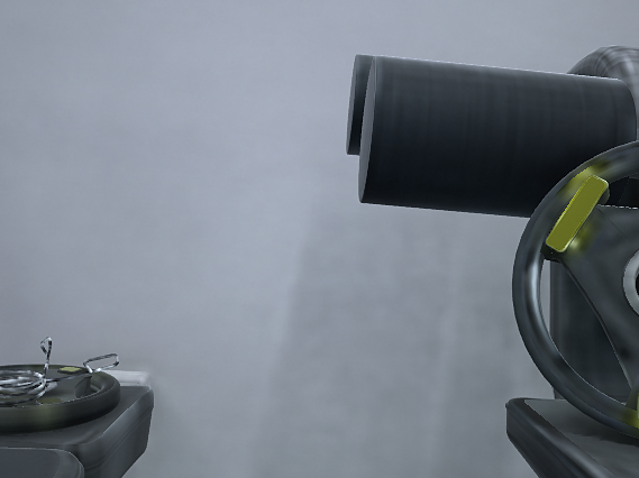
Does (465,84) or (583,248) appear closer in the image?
(583,248)

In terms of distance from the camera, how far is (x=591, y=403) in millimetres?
569

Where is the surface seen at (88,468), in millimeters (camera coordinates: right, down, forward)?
(-226, 224, 690)

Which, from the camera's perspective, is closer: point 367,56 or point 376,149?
point 376,149

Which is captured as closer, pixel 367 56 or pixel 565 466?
pixel 565 466

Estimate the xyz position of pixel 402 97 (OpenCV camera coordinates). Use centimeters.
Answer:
(7.5, -12.8, 64.2)

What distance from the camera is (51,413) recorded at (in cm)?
71.7

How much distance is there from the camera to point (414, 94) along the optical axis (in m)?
0.643

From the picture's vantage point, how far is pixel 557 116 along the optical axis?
64.4 cm

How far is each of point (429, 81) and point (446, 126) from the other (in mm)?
46

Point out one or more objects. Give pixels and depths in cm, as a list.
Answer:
- silver spring barbell clip [39, 380]: 74.1 cm

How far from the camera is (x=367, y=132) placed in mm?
676

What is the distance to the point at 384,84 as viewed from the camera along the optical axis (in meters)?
0.646

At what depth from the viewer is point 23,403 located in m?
0.738

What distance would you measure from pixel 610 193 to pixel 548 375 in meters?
0.190

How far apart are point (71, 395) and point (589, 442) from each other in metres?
0.534

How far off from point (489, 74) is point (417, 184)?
0.123 metres

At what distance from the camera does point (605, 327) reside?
58.3 cm
